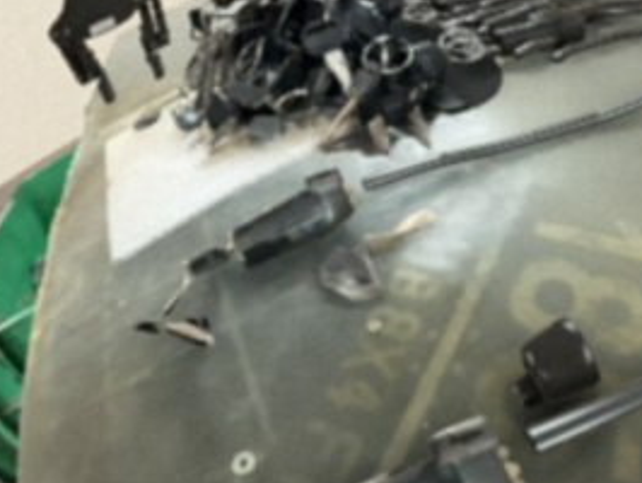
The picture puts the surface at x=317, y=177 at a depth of 210 mm.
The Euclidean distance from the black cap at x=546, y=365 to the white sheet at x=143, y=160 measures 319 mm.
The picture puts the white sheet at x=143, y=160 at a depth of 364 mm.
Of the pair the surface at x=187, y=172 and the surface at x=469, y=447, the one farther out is the surface at x=187, y=172.
